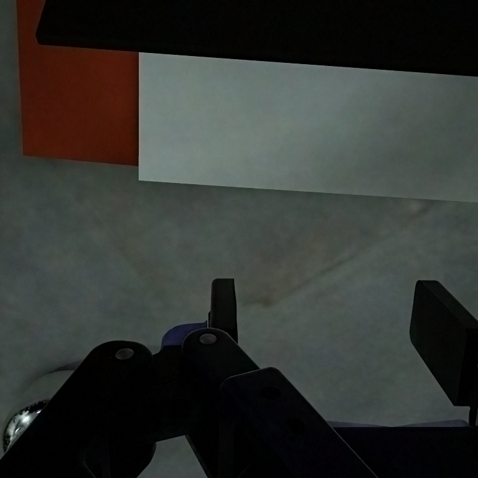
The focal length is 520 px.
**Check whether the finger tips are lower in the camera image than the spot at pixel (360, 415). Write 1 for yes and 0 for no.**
0.

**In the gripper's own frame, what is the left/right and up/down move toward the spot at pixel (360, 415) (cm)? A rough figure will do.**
The gripper should go 7cm right and 19cm down.

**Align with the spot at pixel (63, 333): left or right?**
Left, I think.

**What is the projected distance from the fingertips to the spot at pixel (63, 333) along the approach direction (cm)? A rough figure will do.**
Estimated 17cm.

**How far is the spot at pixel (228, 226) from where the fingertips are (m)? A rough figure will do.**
About 0.17m straight-line.

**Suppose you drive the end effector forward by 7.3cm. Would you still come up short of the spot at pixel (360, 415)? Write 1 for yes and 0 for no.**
1

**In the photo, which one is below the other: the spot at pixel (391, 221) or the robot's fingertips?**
In the photo, the robot's fingertips are below the spot at pixel (391, 221).

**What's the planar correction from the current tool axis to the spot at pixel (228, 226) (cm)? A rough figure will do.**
It's 3cm left and 3cm down in the gripper's frame.

